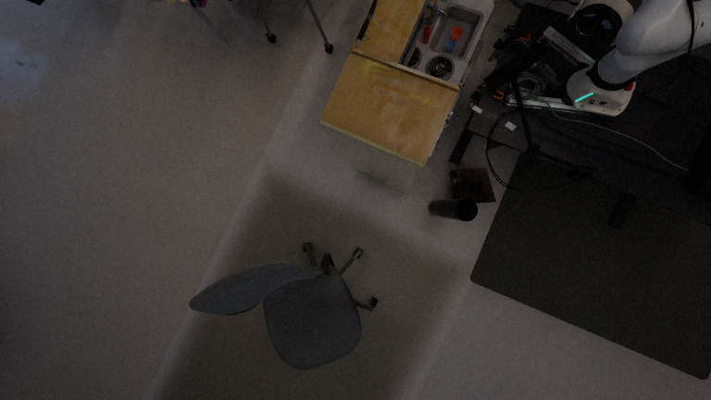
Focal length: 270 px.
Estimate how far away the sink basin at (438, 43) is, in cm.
129.4
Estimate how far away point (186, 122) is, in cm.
213.2
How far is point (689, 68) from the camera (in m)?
1.071
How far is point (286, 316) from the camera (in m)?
1.391
